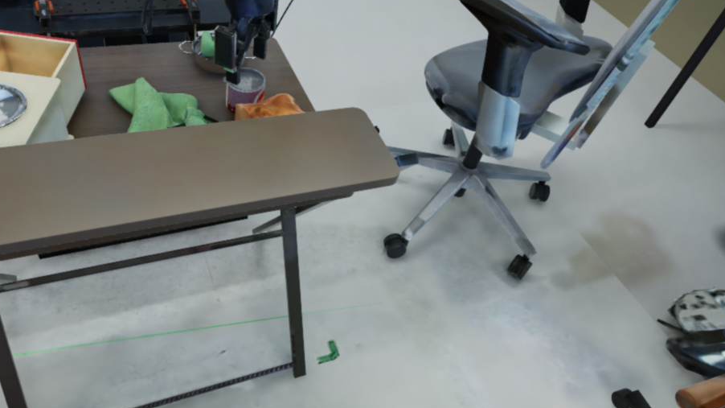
the depth at the grey office chair at (x=500, y=100), in meters? Leave out the unit.
1.31

the depth at the point at (x=467, y=75), in meters? Leave out the unit.
1.52

How far off is the point at (x=591, y=352) from whoever took this picture, in meters? Leave out the unit.
1.62

From the camera's viewpoint, is the point at (x=264, y=211) closer in than the point at (x=139, y=336)? Return a boolean.
True

how far is the point at (x=264, y=211) from the grey office chair at (x=500, y=100) in real life
(in meters) Leave out the unit.
0.72

What's the distance from my viewpoint to the point at (x=587, y=164), in meters? Leave out the unit.
2.23

